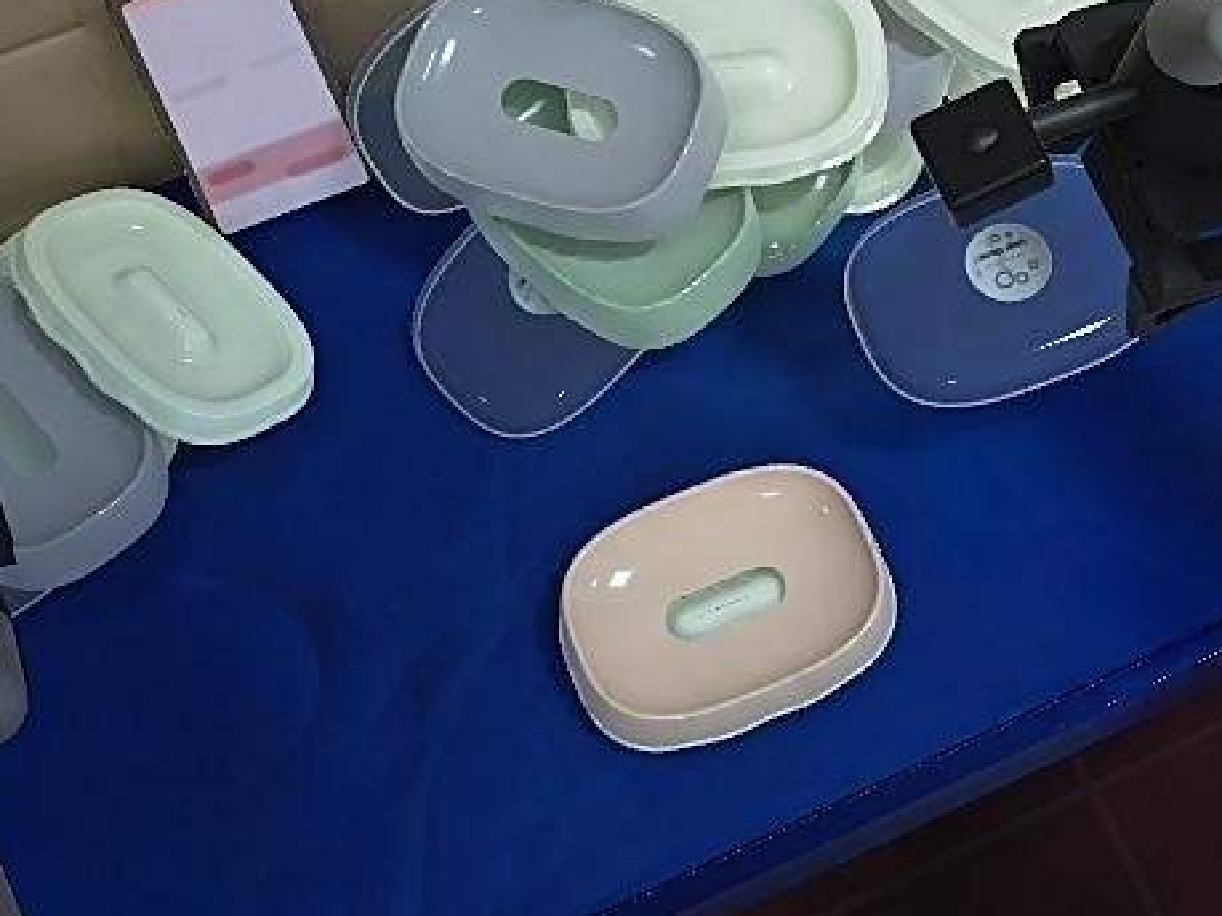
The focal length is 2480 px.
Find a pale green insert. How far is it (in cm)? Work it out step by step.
Location: (70, 267)
Opposite edges: (53, 205), (274, 425)
Size in pixels = sqrt((274 - 53)**2 + (425 - 205)**2) = 312 px
Physical size ~ 13.9 cm
Depth = focal length * physical size / size in pixels = 2480 * 13.9 / 312 = 110.5 cm
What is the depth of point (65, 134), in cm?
107.7
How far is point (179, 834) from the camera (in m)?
1.01
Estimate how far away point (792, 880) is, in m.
1.04
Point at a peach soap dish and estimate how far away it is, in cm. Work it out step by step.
Location: (831, 568)
Opposite edges: (572, 668), (875, 541)
Size in pixels = sqrt((875 - 572)**2 + (668 - 541)**2) = 329 px
Physical size ~ 13.5 cm
Depth = focal length * physical size / size in pixels = 2480 * 13.5 / 329 = 101.8 cm
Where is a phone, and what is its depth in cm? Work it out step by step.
Location: (240, 49)
Opposite edges: (160, 120), (321, 46)
Size in pixels = sqrt((321 - 160)**2 + (120 - 46)**2) = 177 px
Physical size ~ 7.5 cm
Depth = focal length * physical size / size in pixels = 2480 * 7.5 / 177 = 105.1 cm
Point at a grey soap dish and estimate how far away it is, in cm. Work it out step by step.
Location: (597, 54)
Opposite edges: (405, 64), (721, 156)
Size in pixels = sqrt((721 - 405)**2 + (156 - 64)**2) = 329 px
Physical size ~ 14.0 cm
Depth = focal length * physical size / size in pixels = 2480 * 14.0 / 329 = 105.5 cm
